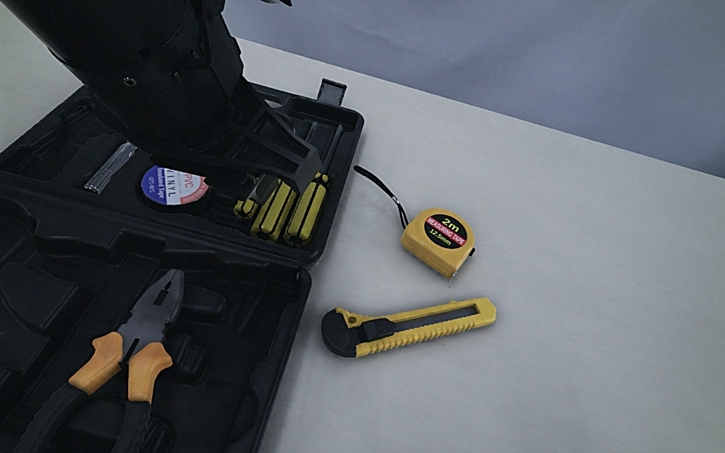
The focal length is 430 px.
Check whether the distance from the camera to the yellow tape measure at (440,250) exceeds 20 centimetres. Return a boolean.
true
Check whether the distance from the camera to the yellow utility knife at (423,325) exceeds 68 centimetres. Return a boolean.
false
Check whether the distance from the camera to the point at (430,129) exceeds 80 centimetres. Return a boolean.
false
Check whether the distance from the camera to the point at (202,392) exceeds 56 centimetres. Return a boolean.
false
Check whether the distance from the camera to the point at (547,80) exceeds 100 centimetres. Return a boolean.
false
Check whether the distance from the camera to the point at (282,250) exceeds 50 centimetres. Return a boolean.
false
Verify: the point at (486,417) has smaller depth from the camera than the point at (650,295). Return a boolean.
true
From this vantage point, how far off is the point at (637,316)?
Measured from the camera, the point at (637,316) is 38.8 centimetres away.
